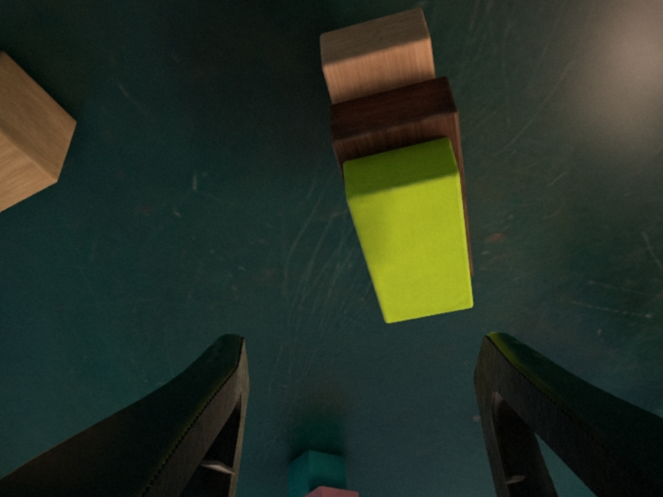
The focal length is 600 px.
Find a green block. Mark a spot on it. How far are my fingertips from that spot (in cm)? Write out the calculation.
Where the fingertips would meet: at (367, 354), depth ≈ 13.0 cm
Green block: at (388, 222), depth ≈ 13.6 cm
Forward = object depth - fingertip depth = 13.6 - 13.0 = 0.6 cm
Right of the fingertips ≈ 0.5 cm
Down from the fingertips ≈ -2.9 cm
Total distance = sqrt(forward^2 + right^2 + down^2) = sqrt(0.6^2 + 0.5^2 + (-2.9)^2) = 3.0 cm
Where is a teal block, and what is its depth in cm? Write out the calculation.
Pixel: (313, 462)
Opposite edges: (288, 478), (346, 474)
Apparent size = sqrt((346 - 288)^2 + (478 - 474)^2) = 58 px
True size ≈ 4.0 cm
Distance = focal length * true size / apparent size = 600 * 4.0 / 58 = 41.4 cm
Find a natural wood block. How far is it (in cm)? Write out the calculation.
Pixel: (344, 61)
Opposite edges: (322, 71), (430, 41)
Apparent size = sqrt((430 - 322)^2 + (71 - 41)^2) = 112 px
True size ≈ 2.4 cm
Distance = focal length * true size / apparent size = 600 * 2.4 / 112 = 12.9 cm
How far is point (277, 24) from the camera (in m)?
0.17
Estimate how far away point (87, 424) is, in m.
0.36
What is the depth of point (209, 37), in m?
0.17
